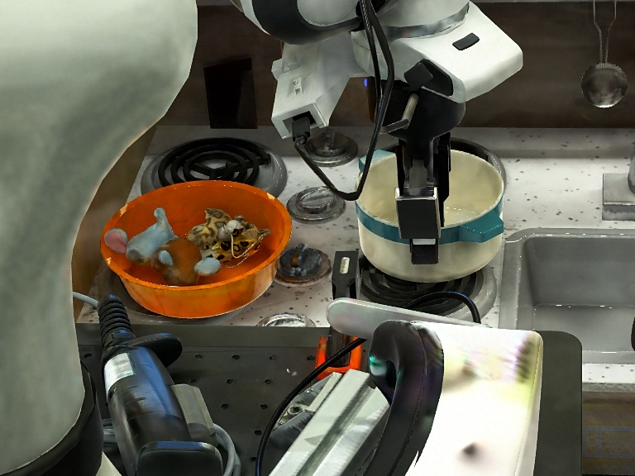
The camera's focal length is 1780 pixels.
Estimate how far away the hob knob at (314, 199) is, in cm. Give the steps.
True span ~ 3.7 cm
Edges: (296, 199), (337, 199)
Span in pixels = 337 - 296 = 41 px
Distance = focal length * true span / span in pixels = 1780 * 3.7 / 41 = 160.6 cm
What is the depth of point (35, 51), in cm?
69.5
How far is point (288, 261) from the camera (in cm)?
151.5
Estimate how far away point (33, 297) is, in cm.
76.9
